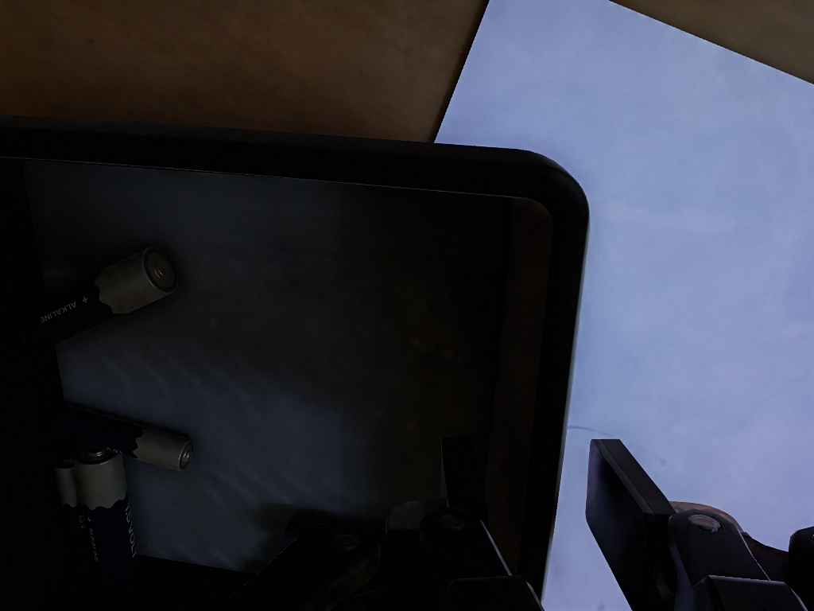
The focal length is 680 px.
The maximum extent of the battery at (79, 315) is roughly 5.1 cm.
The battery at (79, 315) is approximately 1.4 cm in width.
